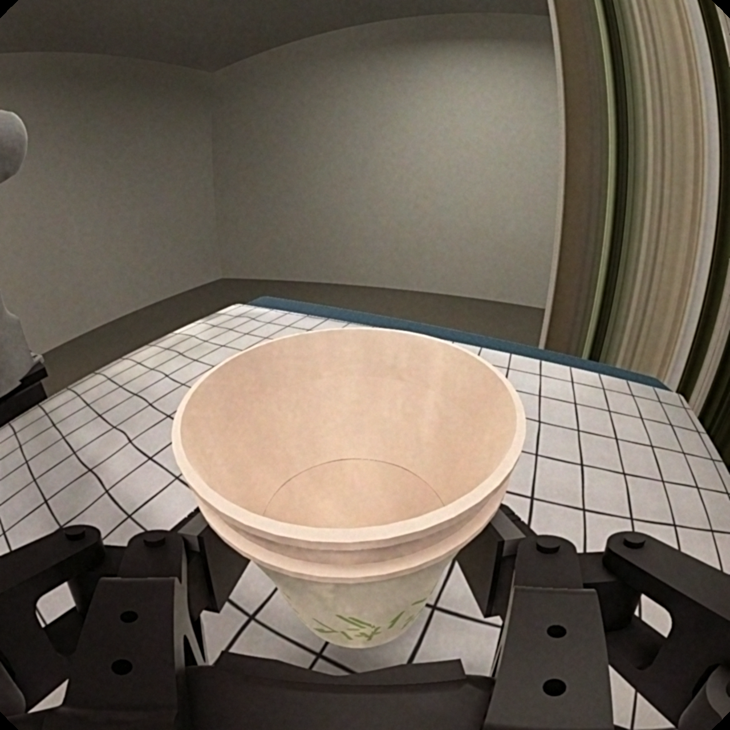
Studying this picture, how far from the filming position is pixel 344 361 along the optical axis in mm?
106

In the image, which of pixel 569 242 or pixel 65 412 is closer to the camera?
pixel 65 412

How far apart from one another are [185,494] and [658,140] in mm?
1163

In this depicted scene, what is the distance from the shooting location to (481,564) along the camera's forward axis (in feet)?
0.226

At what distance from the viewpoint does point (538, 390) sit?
316 mm

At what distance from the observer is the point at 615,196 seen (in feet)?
2.265

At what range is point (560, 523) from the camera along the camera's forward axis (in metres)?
0.174

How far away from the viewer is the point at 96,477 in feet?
0.666

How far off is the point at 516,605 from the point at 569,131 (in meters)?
1.103

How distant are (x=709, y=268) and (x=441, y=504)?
103.9 cm

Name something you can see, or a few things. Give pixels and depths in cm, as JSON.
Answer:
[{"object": "paper cup", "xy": [360, 491], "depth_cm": 12.3}]

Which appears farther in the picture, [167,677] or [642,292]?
[642,292]

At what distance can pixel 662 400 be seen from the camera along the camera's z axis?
283 millimetres

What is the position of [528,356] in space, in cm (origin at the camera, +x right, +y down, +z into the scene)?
(20.2, -1.0, 39.7)

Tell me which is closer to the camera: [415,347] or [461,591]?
[415,347]

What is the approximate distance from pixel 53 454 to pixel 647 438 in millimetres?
534

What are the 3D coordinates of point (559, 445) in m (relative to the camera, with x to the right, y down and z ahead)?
(0.154, 0.063, 0.240)

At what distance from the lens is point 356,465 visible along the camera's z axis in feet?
0.388
